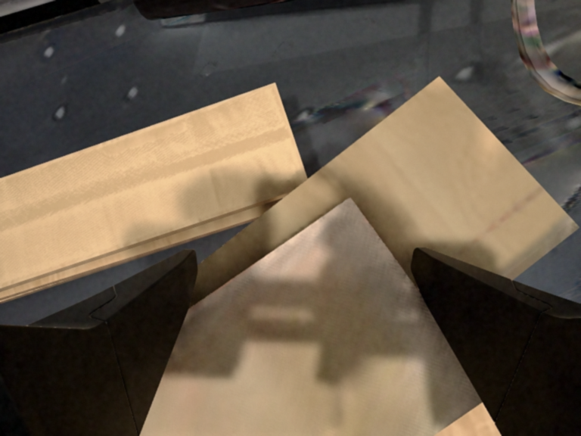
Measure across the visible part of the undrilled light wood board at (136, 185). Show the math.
Actual span ≈ 9.1 cm
Edge pixels: (120, 136), (155, 239)
Apparent span = √((155 − 120)² + (239 − 136)²) = 109 px
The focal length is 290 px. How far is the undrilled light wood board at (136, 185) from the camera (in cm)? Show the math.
Depth = focal length × actual span / apparent span = 290 × 9.1 / 109 = 24.2 cm
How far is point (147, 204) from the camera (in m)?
0.232
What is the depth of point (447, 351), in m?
0.109
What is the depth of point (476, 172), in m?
0.128
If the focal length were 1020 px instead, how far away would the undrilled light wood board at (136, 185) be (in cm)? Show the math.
Depth = focal length × actual span / apparent span = 1020 × 9.1 / 109 = 85.2 cm
